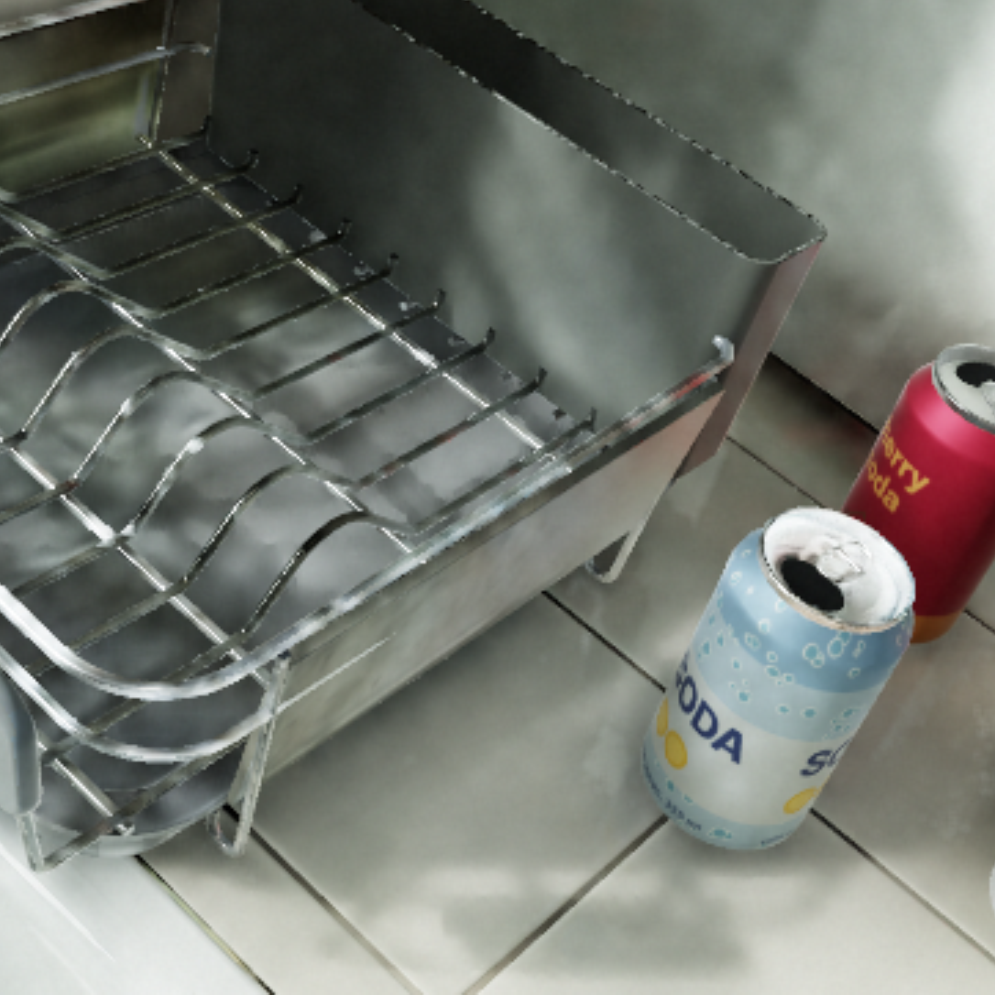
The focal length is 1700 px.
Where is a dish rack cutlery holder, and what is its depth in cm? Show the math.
Location: (493, 144)
Endpoints: (403, 294), (555, 52)
Size in the image = √((555 − 403)² + (294 − 52)²) = 286 px
Physical size ≈ 12.4 cm
Distance = focal length × physical size / size in the image = 1700 × 12.4 / 286 = 73.7 cm
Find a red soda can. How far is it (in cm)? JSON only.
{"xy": [968, 485], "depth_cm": 66.3}
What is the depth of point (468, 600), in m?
0.58
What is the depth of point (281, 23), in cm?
74.1
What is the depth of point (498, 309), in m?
0.72
